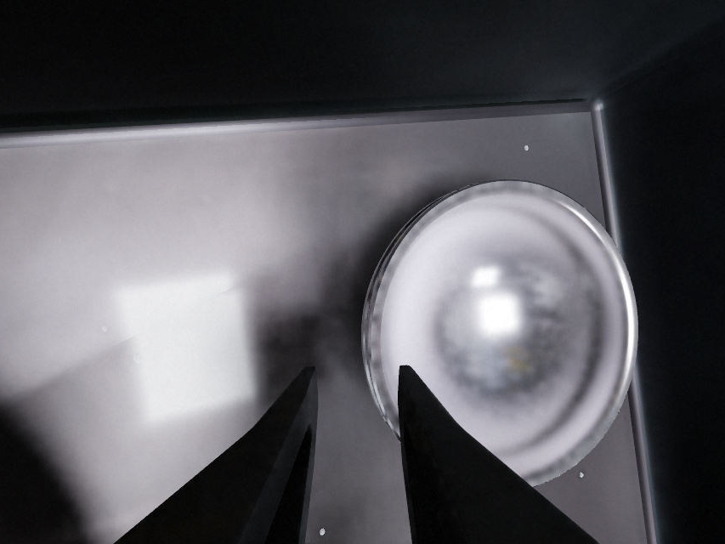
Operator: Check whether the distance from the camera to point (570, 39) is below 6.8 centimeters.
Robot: no
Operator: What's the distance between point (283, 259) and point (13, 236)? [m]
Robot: about 0.108 meters
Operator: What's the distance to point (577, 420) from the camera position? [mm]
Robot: about 160 millimeters
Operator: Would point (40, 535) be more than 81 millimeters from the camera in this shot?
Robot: yes
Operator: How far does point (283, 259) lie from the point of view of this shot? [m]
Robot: about 0.181 meters
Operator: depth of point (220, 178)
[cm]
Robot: about 17.3 centimeters
